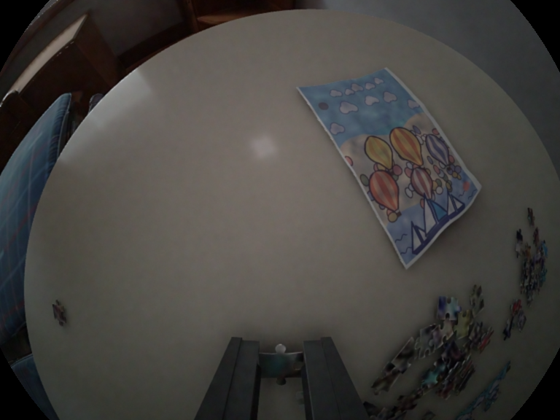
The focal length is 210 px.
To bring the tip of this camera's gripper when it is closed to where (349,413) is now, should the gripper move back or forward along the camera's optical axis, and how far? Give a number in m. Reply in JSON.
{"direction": "back", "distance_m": 0.038}

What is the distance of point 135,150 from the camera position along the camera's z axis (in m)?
0.127

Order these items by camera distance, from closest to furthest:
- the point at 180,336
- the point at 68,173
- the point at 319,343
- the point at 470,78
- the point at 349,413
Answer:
the point at 349,413 < the point at 319,343 < the point at 180,336 < the point at 68,173 < the point at 470,78

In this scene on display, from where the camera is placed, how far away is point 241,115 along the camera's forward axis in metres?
0.132

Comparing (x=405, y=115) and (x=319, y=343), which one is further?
(x=405, y=115)

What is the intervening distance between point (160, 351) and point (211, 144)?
134 mm

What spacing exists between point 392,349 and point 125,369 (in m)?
0.174

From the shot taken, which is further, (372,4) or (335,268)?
(372,4)

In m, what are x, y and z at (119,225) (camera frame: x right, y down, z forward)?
(-0.106, 0.010, 0.114)

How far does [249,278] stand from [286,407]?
3.33 inches

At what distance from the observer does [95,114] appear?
13.9 cm

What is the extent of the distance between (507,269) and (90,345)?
342mm

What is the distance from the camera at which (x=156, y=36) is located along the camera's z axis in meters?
1.088

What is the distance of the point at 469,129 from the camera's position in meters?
0.134

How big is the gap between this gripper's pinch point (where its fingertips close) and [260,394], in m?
0.043

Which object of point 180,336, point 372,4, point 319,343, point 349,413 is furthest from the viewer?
point 372,4

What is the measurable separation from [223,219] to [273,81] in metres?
0.106

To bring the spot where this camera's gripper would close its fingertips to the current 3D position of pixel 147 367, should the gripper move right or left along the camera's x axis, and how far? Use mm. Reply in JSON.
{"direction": "left", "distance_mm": 85}

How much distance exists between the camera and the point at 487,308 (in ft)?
0.322

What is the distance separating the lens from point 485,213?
11.6cm

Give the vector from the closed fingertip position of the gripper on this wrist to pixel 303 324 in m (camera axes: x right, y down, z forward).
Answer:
(0.012, -0.006, 0.024)

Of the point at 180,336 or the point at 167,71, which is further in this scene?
the point at 167,71

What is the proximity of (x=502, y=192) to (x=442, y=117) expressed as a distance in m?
0.090

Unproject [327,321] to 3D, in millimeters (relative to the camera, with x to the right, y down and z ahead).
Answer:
(25, 59, 102)

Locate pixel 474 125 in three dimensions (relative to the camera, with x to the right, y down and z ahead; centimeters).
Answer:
(18.9, -8.2, 13.6)

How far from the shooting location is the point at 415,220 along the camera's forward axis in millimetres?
112

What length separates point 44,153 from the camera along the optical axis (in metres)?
0.350
